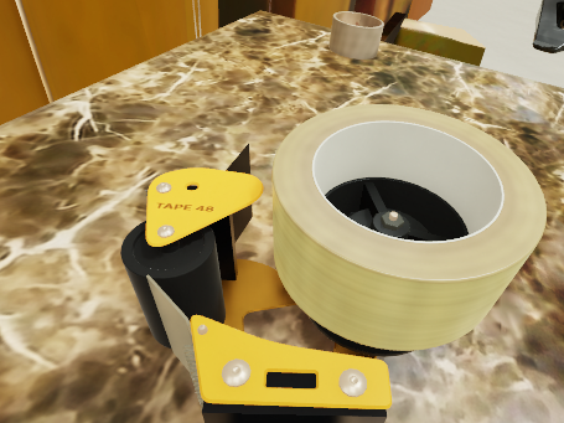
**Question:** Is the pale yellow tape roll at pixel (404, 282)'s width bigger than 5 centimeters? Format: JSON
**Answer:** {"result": true}

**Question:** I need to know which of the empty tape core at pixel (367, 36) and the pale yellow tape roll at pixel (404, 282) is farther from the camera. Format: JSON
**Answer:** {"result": "empty tape core"}

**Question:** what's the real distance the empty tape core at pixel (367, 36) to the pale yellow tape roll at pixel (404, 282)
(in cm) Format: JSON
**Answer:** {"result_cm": 59.5}

